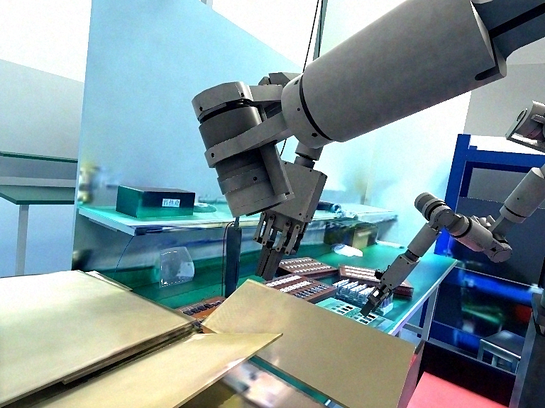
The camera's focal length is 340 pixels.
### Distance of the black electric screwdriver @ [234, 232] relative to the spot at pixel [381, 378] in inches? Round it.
It comes to 26 in.

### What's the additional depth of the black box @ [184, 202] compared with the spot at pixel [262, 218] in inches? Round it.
15 in behind.

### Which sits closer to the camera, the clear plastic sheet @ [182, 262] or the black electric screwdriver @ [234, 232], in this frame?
Should be the black electric screwdriver.

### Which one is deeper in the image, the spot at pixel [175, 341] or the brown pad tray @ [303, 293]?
The brown pad tray @ [303, 293] is further.

